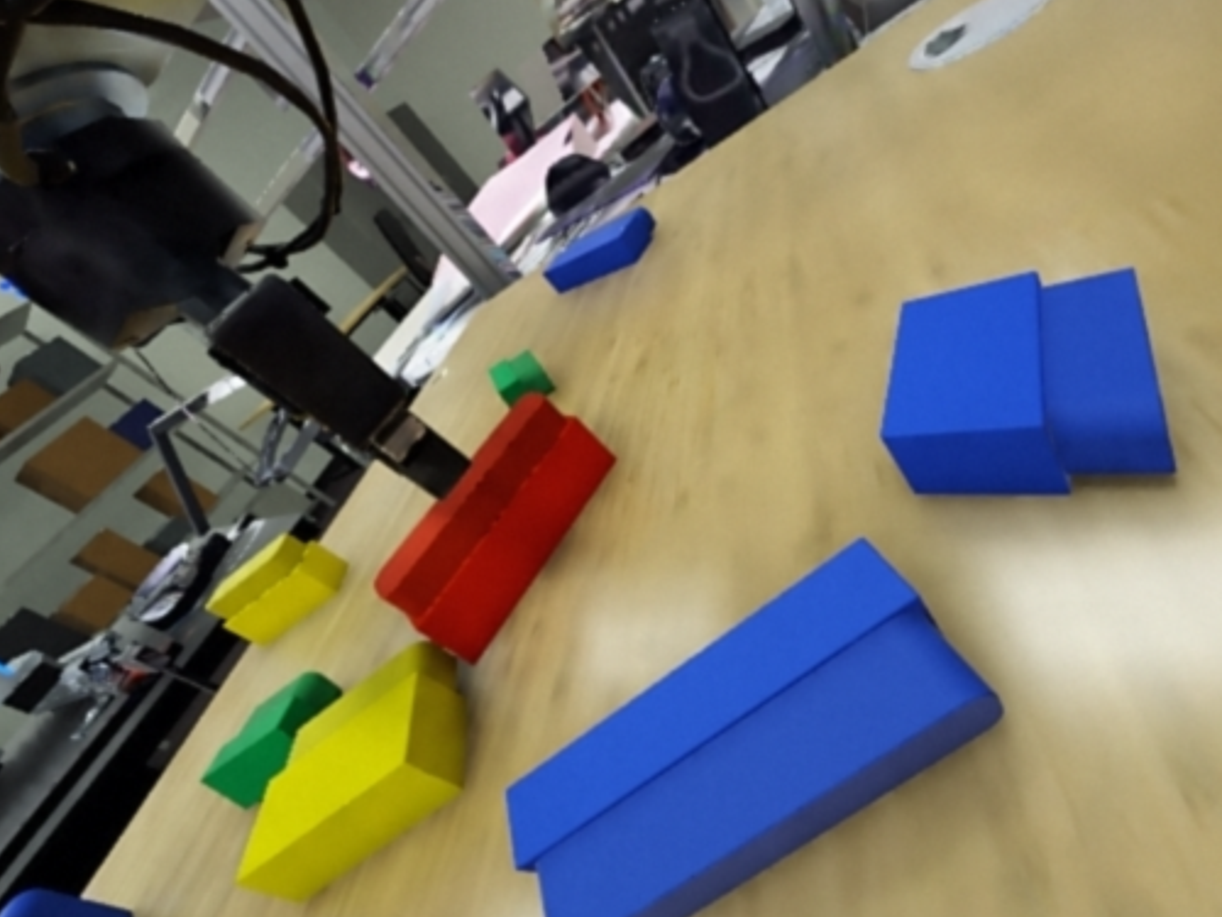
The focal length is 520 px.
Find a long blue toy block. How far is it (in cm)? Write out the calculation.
Location: (626, 827)
Edge pixels: (540, 890), (938, 624)
Size in pixels = √((938 − 540)² + (890 − 624)²) = 479 px
Actual size ≈ 11.9 cm
Distance from the camera = focal length × actual size / size in pixels = 520 × 11.9 / 479 = 12.9 cm
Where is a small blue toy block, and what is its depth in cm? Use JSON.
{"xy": [971, 412], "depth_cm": 14.4}
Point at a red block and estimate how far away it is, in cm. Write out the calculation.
Location: (475, 583)
Edge pixels: (418, 631), (568, 416)
Size in pixels = √((568 − 418)² + (631 − 416)²) = 262 px
Actual size ≈ 12.4 cm
Distance from the camera = focal length × actual size / size in pixels = 520 × 12.4 / 262 = 24.6 cm
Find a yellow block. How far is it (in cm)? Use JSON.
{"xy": [384, 729], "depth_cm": 21.2}
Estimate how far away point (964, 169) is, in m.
0.274
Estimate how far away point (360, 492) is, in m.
0.568
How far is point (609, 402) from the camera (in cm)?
34.8
